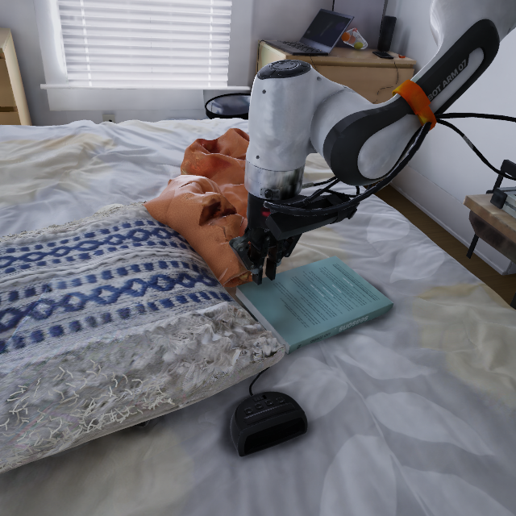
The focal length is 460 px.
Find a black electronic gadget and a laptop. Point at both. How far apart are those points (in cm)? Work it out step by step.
Black electronic gadget: at (276, 427), depth ≈ 59.1 cm
Laptop: at (293, 50), depth ≈ 244.2 cm
Offset in the image plane ≈ 132.4 cm
Depth offset = 244.2 - 59.1 = 185.1 cm
Distance = √(offset in the image plane² + depth offset²) = √(132.4² + 185.1²) = 227.6 cm
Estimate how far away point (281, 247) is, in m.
0.767
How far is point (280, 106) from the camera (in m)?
0.591
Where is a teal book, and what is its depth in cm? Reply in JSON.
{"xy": [318, 300], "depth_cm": 80.9}
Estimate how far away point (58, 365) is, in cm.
54.9
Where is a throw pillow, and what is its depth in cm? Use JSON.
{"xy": [110, 295], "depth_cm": 64.7}
